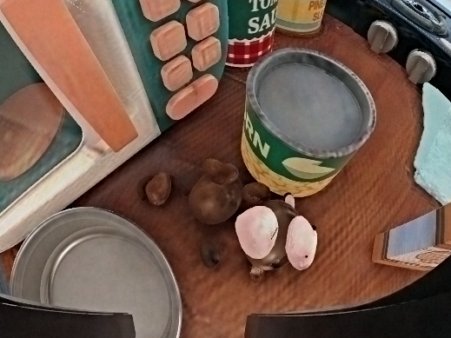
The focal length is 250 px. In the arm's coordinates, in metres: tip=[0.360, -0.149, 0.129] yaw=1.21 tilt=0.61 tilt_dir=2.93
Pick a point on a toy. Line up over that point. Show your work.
Toy: pixel (278, 226)
Going straight down, the gripper lands at: (200, 309)
Error right in the picture ≈ 0.038 m
Error up in the picture ≈ 0.039 m
Picture right, in the arm's axes = (cos(yaw), sin(yaw)) = (cos(1.21), sin(1.21)) = (0.353, 0.936)
Picture up, in the arm's axes = (-sin(yaw), cos(yaw)) = (-0.936, 0.353)
Move = error right × picture right + error up × picture up = 0.038 × (0.353, 0.936) + 0.039 × (-0.936, 0.353) = (-0.023, 0.049) m
Goal = tip + move = (0.360, -0.149) + (-0.023, 0.049) = (0.337, -0.100) m
Length of the move = √((-0.023)² + 0.049²) = 0.054 m
Already lined up (within 0.02 m)? 0.054 ≥ 0.02, so no
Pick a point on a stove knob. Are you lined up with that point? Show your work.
Stove knob: pixel (379, 33)
Going straight down, the gripper lands at: (200, 309)
Error right in the picture ≈ 0.172 m
Error up in the picture ≈ 0.198 m
Picture right, in the arm's axes = (cos(yaw), sin(yaw)) = (cos(1.21), sin(1.21)) = (0.353, 0.936)
Picture up, in the arm's axes = (-sin(yaw), cos(yaw)) = (-0.936, 0.353)
Move = error right × picture right + error up × picture up = 0.172 × (0.353, 0.936) + 0.198 × (-0.936, 0.353) = (-0.125, 0.231) m
Goal = tip + move = (0.360, -0.149) + (-0.125, 0.231) = (0.235, 0.082) m
Length of the move = √((-0.125)² + 0.231²) = 0.263 m
Lined up (within 0.02 m)? 0.263 ≥ 0.02, so no
